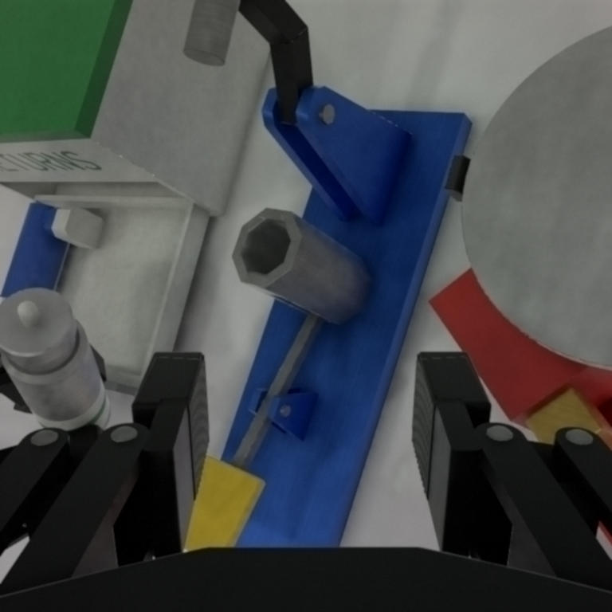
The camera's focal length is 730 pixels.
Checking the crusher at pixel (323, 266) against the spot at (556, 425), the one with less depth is the spot at (556, 425).
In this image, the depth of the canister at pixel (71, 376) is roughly 0.191 meters.
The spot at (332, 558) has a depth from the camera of 0.073 meters.
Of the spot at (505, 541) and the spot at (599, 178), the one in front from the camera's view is the spot at (505, 541).
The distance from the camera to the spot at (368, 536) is 0.334 meters.
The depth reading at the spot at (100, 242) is 0.483 meters.
